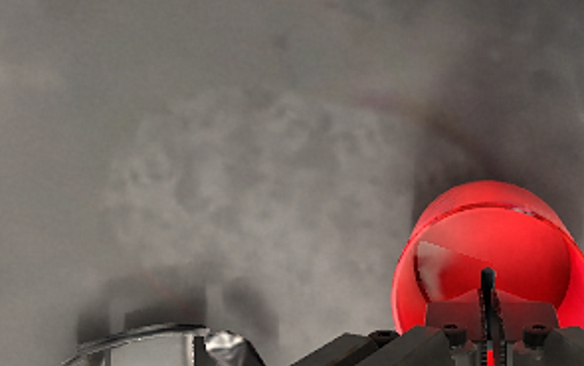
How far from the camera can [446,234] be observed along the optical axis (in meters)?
0.273

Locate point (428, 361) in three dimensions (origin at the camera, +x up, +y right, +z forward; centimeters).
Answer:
(-3.1, 2.4, 15.2)

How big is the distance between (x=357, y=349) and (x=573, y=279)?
135mm

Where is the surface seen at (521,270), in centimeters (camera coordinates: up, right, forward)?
(-2.8, 7.2, 27.0)

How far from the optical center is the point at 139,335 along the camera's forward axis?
0.281 meters

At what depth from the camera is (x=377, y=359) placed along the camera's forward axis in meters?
0.144

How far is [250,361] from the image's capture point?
0.278m

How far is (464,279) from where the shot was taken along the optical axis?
27.4 centimetres

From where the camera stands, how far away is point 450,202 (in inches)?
9.57

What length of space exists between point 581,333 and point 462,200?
0.091m

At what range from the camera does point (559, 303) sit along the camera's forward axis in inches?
10.59

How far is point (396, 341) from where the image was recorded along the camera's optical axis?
15.2 cm

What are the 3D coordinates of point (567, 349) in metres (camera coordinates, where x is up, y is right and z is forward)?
(-0.029, 0.047, 0.147)

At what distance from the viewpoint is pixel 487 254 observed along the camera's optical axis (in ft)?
0.891
